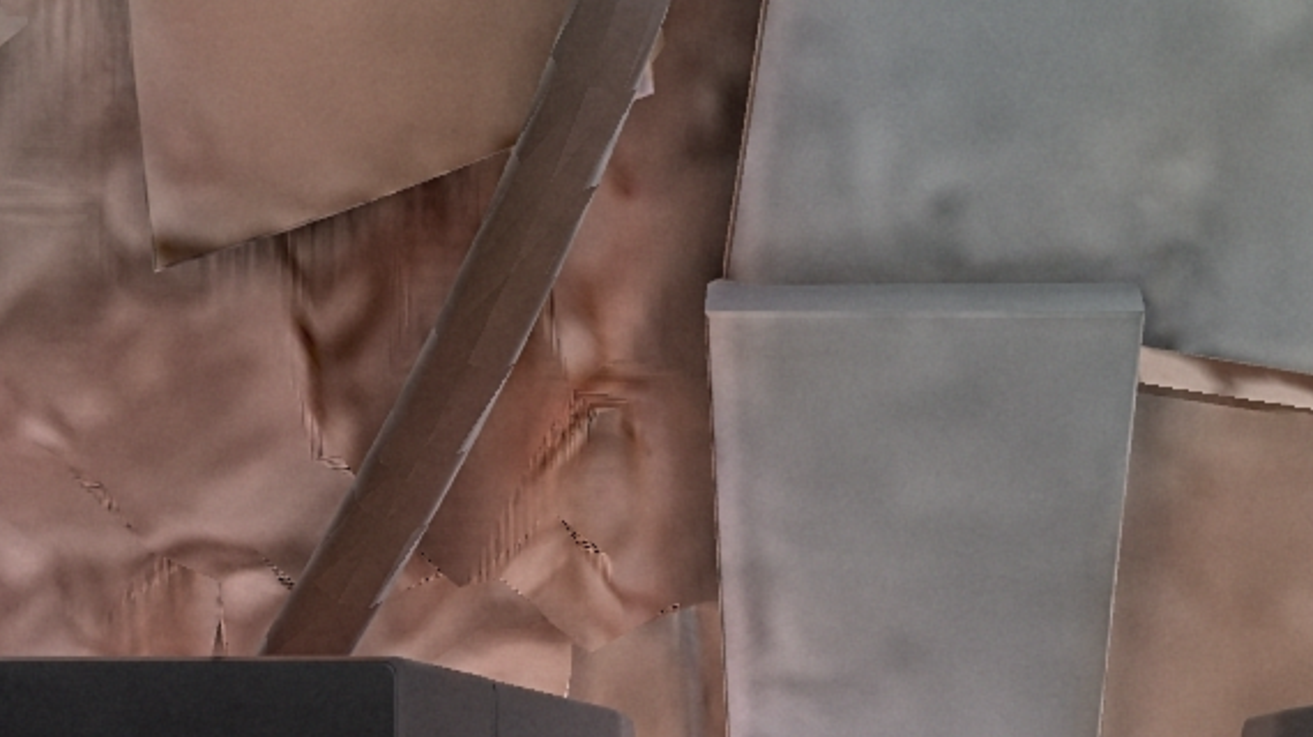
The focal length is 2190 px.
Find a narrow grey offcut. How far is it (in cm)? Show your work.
Location: (936, 484)
Edge pixels: (719, 572), (1116, 572)
Size in pixels = 1116 − 719 = 397 px
Real size ≈ 3.3 cm
Distance from the camera = focal length × real size ÷ size in pixels = 2190 × 3.3 ÷ 397 = 18.2 cm
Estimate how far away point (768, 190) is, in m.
0.17
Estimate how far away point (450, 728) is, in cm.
12.9
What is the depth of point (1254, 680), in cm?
20.4
